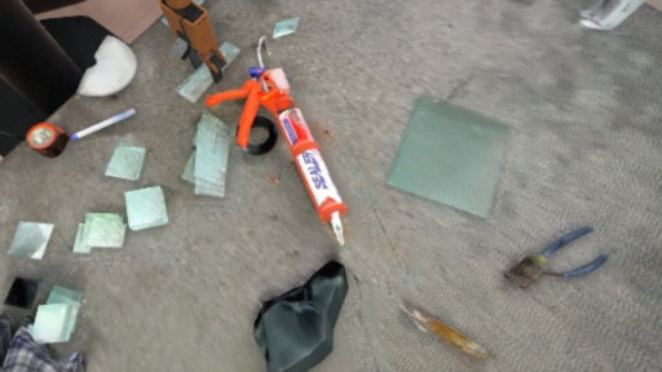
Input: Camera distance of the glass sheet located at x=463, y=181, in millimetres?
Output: 928
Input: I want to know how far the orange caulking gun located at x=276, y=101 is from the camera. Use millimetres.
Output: 938
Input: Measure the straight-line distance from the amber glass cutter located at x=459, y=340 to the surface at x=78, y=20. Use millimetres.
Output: 1404
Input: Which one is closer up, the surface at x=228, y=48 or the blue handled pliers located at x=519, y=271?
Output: blue handled pliers located at x=519, y=271
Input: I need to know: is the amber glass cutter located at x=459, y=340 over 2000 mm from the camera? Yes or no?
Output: no
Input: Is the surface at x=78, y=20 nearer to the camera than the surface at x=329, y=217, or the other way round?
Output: surface at x=329, y=217
